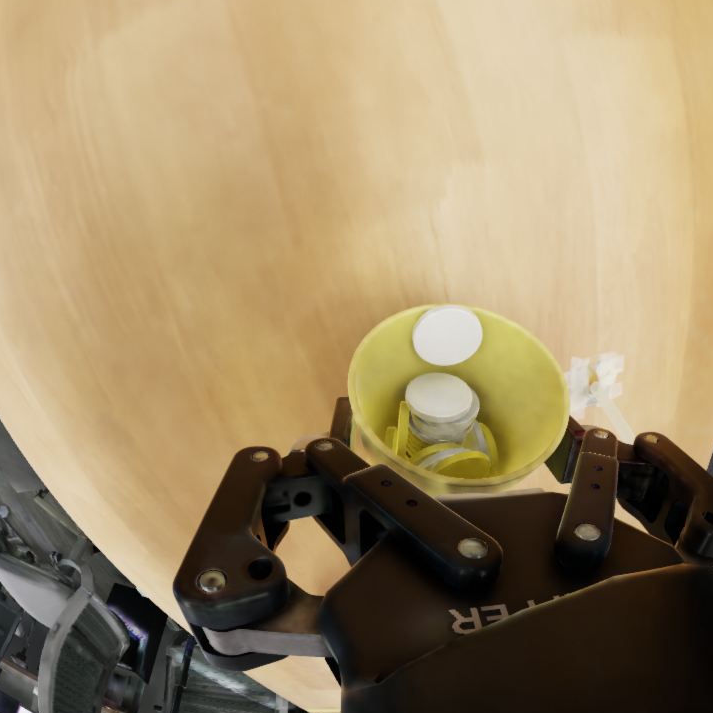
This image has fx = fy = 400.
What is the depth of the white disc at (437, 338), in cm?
16.0
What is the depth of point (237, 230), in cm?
18.0
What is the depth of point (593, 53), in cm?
14.0
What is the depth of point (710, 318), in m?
0.210
